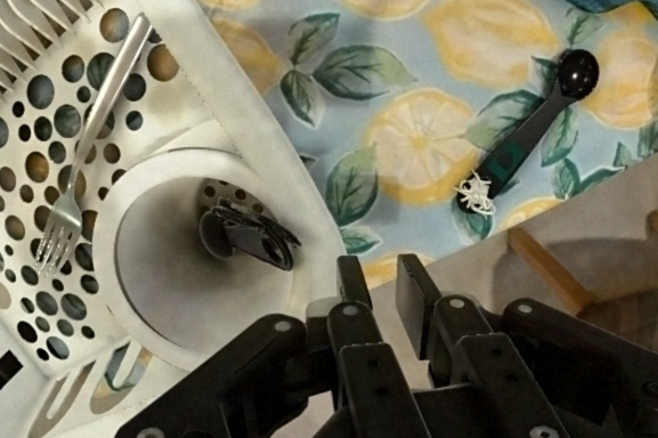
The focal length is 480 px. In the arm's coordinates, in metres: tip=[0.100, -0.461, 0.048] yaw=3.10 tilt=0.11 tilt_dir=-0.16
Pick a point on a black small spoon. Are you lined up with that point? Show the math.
Black small spoon: at (516, 148)
Going straight down, the gripper lands at: (360, 181)
Offset right in the image ≈ 0.101 m
Offset up in the image ≈ 0.025 m
Image right, in the arm's axes = (cos(yaw), sin(yaw)) = (cos(3.10), sin(3.10)) = (-0.999, 0.042)
Image up, in the arm's axes = (-sin(yaw), cos(yaw)) = (-0.042, -0.999)
Move = offset right × image right + offset up × image up = 0.101 × (-0.999, 0.042) + 0.025 × (-0.042, -0.999) = (-0.102, -0.021) m
Goal = tip + move = (0.100, -0.461) + (-0.102, -0.021) = (-0.002, -0.482) m
Distance to move = √((-0.102)² + (-0.021)²) = 0.104 m
Lined up (within 0.02 m)? 0.104 ≥ 0.02, so no
